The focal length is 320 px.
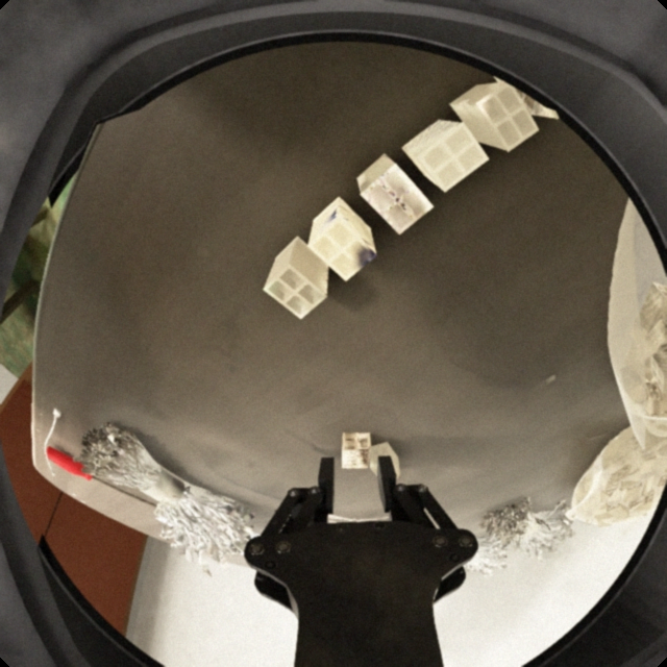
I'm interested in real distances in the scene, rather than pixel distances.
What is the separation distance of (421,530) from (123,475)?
24.0 cm

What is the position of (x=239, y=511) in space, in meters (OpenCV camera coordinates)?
(-0.093, 0.176, 0.275)

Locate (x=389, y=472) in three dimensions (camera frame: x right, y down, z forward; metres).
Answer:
(0.029, 0.072, 0.154)

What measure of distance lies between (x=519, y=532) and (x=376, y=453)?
26.2 centimetres

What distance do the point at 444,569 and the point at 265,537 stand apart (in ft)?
0.226

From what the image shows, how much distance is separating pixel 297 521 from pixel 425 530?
0.054m

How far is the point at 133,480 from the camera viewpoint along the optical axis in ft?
0.705

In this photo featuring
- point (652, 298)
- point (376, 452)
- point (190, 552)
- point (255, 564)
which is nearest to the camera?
point (255, 564)

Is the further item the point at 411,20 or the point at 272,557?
the point at 272,557

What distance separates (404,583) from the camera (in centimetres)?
8.4

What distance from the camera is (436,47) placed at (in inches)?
0.43

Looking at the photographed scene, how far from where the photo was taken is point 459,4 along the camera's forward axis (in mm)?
11

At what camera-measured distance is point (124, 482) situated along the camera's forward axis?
0.217 m

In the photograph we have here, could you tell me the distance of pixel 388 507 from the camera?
0.132 m

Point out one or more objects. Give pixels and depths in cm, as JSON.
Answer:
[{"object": "loose cream connector block", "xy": [360, 444], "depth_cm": 19.4}]

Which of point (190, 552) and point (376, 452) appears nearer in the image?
point (376, 452)

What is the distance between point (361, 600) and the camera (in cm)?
7.8

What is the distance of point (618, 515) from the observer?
0.202 meters
